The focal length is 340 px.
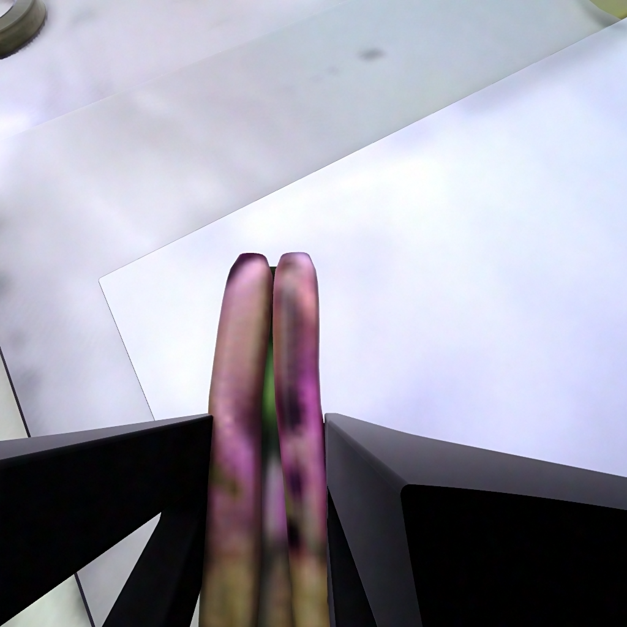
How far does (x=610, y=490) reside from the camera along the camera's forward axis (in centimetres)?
1.5

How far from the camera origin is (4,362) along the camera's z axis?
12.9cm

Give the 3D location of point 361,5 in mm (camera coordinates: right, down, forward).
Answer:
(29, -185, 207)

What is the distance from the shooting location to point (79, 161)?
16.4cm

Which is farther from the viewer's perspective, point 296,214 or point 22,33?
point 22,33

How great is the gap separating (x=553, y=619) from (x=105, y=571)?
13.0 cm

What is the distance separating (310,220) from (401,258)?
4.2 centimetres

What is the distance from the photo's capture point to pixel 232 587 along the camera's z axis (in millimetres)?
51

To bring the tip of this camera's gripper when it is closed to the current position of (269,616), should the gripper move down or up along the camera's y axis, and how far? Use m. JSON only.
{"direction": "down", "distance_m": 0.022}

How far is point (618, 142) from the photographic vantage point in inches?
6.47

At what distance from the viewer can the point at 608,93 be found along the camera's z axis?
0.579 feet

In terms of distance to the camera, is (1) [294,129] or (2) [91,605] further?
(1) [294,129]

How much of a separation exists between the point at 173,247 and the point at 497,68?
0.194 meters

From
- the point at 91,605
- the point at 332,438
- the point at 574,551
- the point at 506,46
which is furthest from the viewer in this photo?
the point at 506,46

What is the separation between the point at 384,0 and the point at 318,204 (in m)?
0.157

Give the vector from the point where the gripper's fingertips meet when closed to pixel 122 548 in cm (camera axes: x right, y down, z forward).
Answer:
(-5.2, 4.8, 4.1)

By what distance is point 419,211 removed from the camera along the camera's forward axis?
15.1cm

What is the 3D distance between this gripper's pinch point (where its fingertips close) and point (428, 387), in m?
0.075

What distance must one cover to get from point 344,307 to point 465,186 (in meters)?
0.082

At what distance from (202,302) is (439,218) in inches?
4.19

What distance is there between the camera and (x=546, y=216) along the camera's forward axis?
150 mm

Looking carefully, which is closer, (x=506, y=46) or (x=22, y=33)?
(x=506, y=46)

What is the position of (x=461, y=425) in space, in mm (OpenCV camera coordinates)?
(51, 39, 119)

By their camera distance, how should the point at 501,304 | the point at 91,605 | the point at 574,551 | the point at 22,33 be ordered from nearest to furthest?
the point at 574,551
the point at 91,605
the point at 501,304
the point at 22,33

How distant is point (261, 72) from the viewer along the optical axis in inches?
7.32

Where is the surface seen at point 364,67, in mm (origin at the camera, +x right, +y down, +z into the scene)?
(28, -134, 187)

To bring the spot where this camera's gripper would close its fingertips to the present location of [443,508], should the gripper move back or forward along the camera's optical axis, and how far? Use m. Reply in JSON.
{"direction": "back", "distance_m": 0.035}
